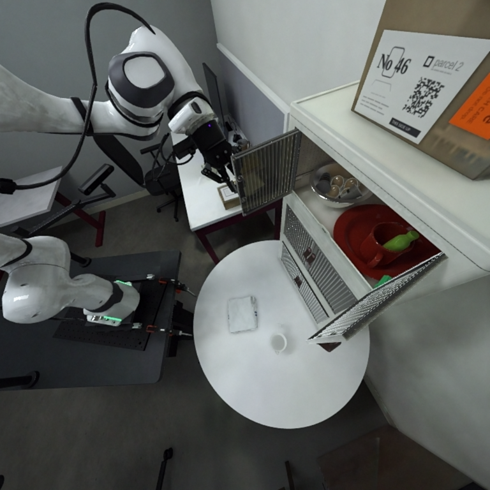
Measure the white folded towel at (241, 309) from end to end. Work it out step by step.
True size ≈ 16.4 cm
Opposite edges: (241, 298), (243, 330)
Apparent size = √((243 - 241)² + (330 - 298)²) = 32 px
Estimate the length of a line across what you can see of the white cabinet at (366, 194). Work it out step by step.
True size ≈ 47.5 cm
Opposite edges: (317, 93), (417, 299)
Apparent size = √((417 - 317)² + (299 - 93)²) = 229 px
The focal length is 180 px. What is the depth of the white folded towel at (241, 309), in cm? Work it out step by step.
Distance = focal length × true size / apparent size = 180 × 16.4 / 32 = 92.2 cm
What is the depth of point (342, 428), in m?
1.212
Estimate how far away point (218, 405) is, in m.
1.354
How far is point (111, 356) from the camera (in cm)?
73.4
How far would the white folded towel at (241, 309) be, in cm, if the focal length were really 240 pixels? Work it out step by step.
Distance = focal length × true size / apparent size = 240 × 16.4 / 32 = 123.0 cm
